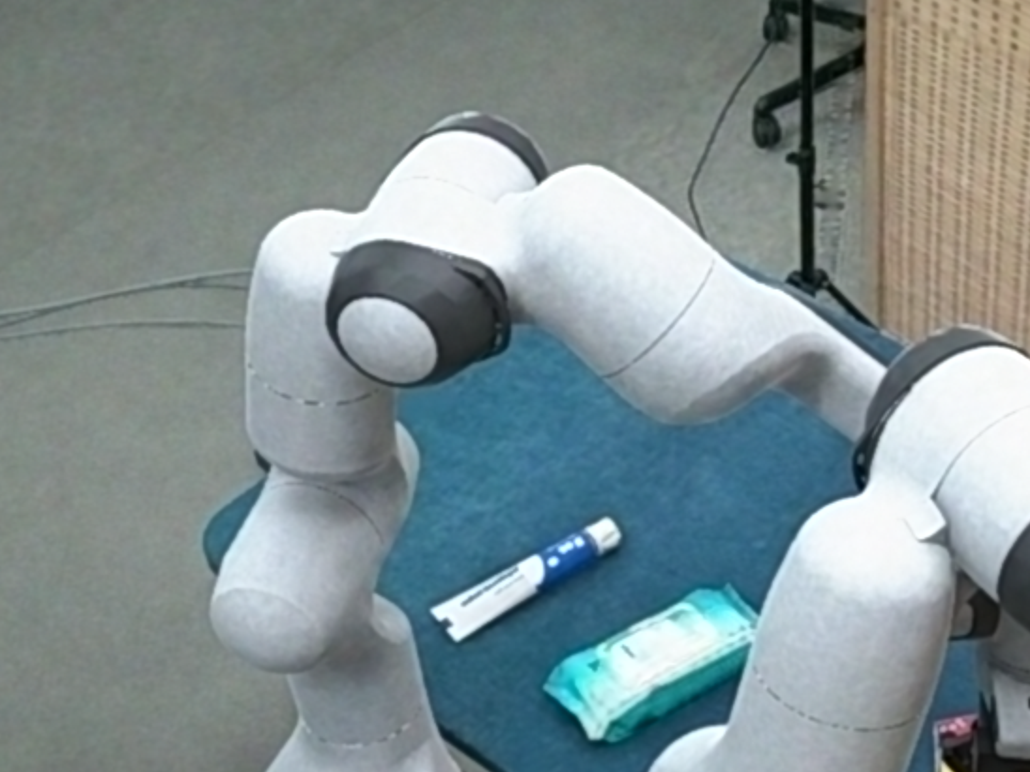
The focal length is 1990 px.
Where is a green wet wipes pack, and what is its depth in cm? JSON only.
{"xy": [647, 688], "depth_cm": 183.9}
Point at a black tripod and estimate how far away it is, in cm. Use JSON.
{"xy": [809, 277], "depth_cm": 286.8}
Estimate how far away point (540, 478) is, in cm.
210.5
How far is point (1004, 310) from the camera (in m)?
2.978
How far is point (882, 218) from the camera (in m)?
3.102
